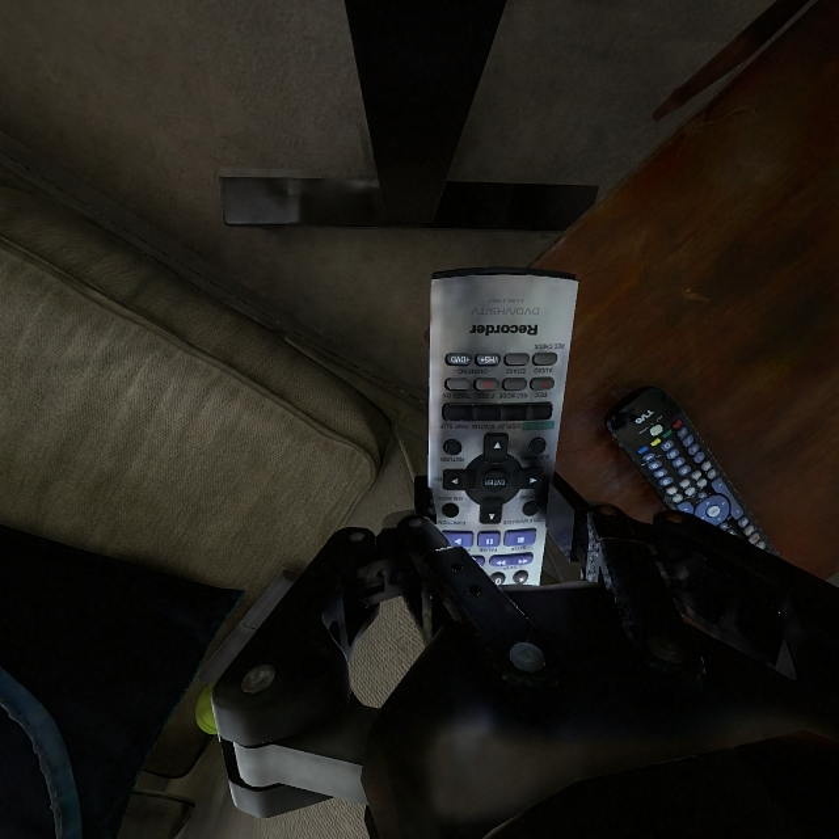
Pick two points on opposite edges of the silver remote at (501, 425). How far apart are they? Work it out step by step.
Physical size ≈ 5.0 cm
Edge pixels: (428, 424), (559, 426)
Apparent size = sqrt((559 - 428)^2 + (426 - 424)^2) = 131 px
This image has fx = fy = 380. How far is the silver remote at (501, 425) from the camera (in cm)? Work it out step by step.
Distance from the camera = focal length * physical size / apparent size = 380 * 5.0 / 131 = 14.5 cm
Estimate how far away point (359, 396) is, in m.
0.485
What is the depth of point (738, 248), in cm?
26.5
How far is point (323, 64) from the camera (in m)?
0.690
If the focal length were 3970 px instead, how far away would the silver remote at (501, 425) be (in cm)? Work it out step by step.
Distance from the camera = focal length * physical size / apparent size = 3970 * 5.0 / 131 = 151.5 cm
